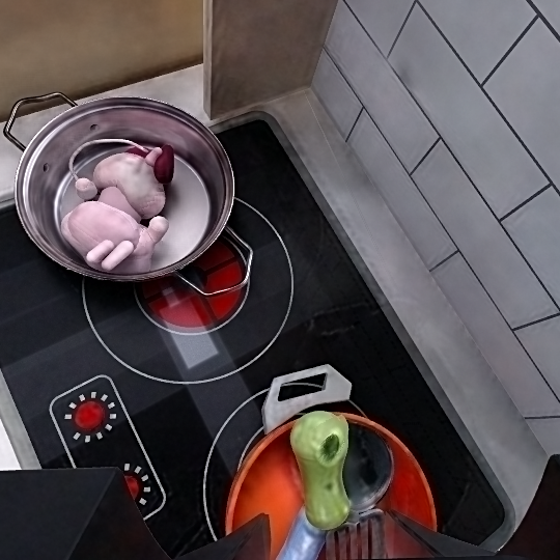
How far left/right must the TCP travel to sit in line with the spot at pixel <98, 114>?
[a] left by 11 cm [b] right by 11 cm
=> a
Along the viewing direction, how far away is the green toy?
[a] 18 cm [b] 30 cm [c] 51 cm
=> a
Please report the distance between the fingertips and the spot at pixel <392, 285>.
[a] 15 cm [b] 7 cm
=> a
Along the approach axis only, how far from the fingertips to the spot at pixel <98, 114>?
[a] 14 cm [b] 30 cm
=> a
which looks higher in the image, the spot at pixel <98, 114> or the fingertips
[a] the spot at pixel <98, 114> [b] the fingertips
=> a
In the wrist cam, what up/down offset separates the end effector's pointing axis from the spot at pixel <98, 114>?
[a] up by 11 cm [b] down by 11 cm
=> a
